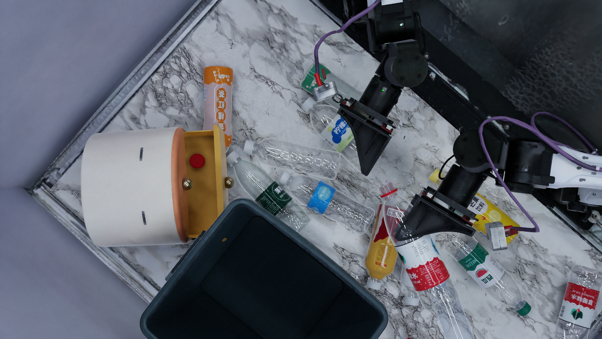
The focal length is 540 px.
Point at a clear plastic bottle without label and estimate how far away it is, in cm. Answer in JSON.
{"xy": [300, 159], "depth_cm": 114.5}
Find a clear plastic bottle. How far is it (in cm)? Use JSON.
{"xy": [396, 207], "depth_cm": 89.0}
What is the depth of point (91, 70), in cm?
108.6
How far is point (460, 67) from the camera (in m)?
1.220
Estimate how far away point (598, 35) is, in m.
1.229
